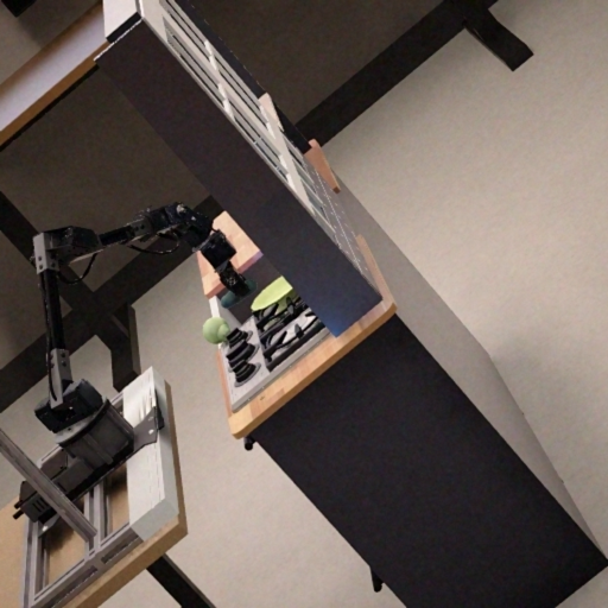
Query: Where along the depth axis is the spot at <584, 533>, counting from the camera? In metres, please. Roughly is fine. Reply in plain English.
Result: Approximately 3.2 meters.
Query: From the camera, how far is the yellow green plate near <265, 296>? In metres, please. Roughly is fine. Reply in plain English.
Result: Estimated at 3.3 meters.
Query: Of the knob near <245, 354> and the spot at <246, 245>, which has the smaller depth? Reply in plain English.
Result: The closer one is the knob near <245, 354>.
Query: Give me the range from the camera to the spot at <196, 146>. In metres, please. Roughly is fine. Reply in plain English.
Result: 2.9 meters from the camera.
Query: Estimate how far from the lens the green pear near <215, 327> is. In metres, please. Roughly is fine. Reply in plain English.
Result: I'd estimate 3.3 meters.
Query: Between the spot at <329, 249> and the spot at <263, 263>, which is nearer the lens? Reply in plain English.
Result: The spot at <329, 249>, it seems.
